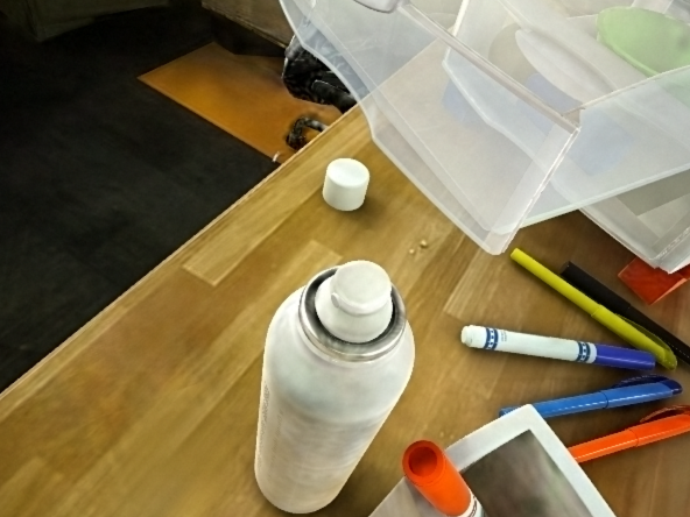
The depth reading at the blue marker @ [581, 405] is 306 mm.
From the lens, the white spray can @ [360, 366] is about 138 mm away.
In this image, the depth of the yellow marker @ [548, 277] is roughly 372 mm.
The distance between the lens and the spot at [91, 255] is 1217 mm.
